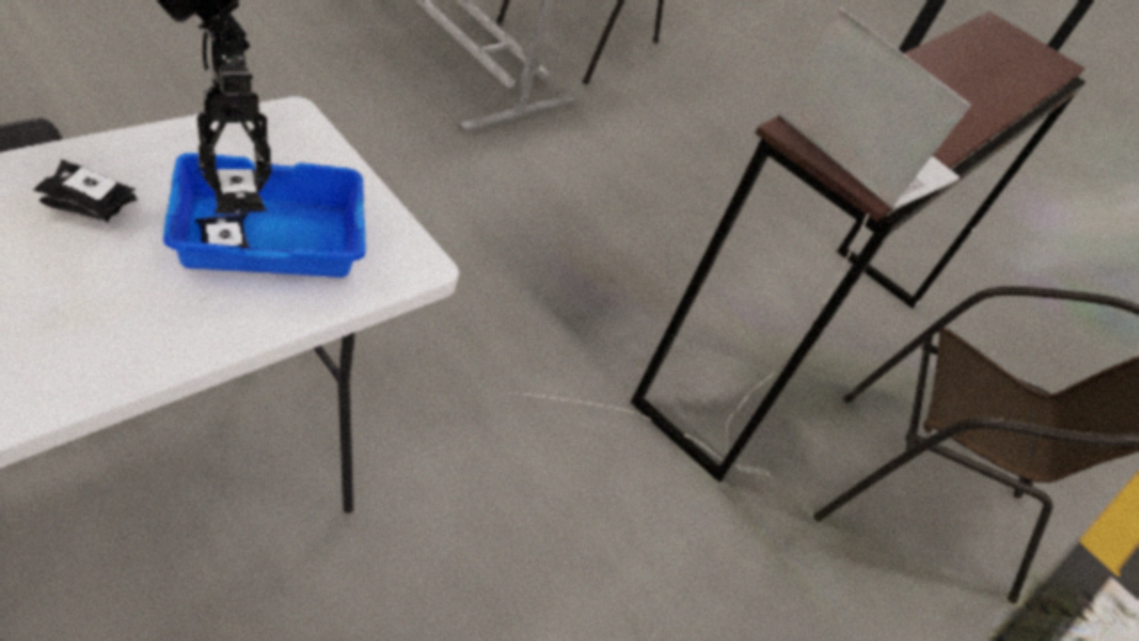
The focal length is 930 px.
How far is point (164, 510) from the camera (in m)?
2.06
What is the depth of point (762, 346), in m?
2.90
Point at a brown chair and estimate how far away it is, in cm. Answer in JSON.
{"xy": [1006, 424], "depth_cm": 204.5}
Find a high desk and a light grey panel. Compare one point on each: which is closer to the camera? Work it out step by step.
High desk: pixel (992, 73), depth ≈ 241.3 cm
Light grey panel: pixel (888, 146), depth ≈ 181.6 cm
Comparison: 181.6 < 241.3
Answer: light grey panel
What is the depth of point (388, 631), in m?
2.00
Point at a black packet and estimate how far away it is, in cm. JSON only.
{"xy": [237, 189], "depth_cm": 150.6}
